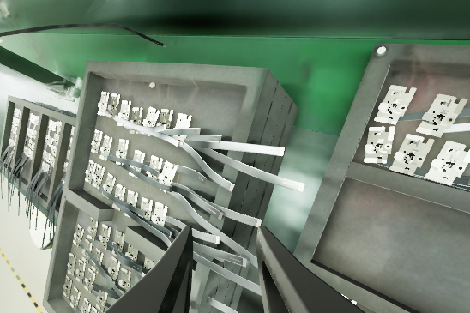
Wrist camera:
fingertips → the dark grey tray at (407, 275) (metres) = 0.224
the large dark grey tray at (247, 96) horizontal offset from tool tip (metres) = 0.025 to the right
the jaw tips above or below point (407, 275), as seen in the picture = above
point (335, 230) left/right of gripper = right
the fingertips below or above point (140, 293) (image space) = above
